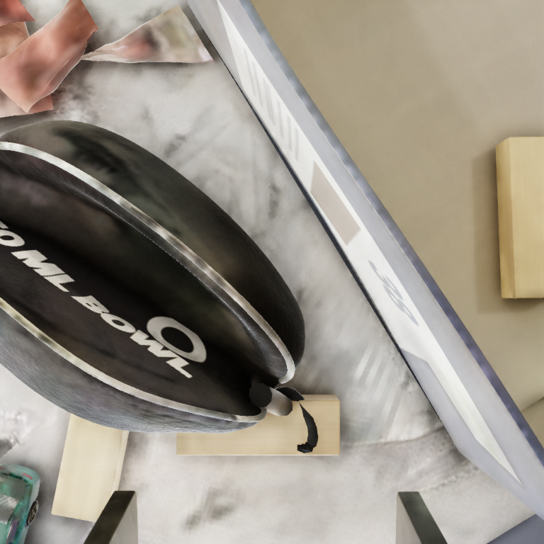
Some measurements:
[request] Who's farther from the camera here, the black case located at x=103, y=334 or the reddish-brown wrapper located at x=54, y=47?
[reply] The reddish-brown wrapper
[request] Pixel x=369, y=104 is how far from the camera (centimeters)?
[reply] Around 26 centimeters
[request] From the camera, how far is pixel x=35, y=329 (centimeters)?
[reply] Around 17 centimeters
[request] Which is farther away in this picture, pixel x=388, y=202 or pixel x=105, y=330?
[reply] Pixel x=388, y=202
[request] Tell me how far into the scene pixel x=538, y=3 sits, measured from the camera. [centimeters]
[reply] Around 26 centimeters
